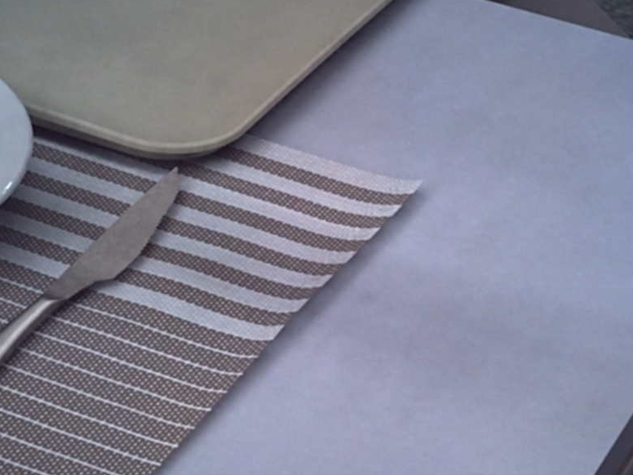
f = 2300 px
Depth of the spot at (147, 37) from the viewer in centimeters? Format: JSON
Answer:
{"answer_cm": 112.9}
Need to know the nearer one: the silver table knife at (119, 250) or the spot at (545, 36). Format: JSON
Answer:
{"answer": "silver table knife at (119, 250)"}
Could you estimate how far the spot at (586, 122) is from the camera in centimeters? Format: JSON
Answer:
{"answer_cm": 109.7}
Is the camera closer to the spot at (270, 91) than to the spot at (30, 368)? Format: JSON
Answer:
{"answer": false}
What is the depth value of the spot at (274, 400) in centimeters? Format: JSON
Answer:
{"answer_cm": 88.9}
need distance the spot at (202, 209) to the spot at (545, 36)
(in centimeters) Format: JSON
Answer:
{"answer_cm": 25.4}
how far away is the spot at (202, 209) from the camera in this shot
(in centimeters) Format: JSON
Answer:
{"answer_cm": 100.0}
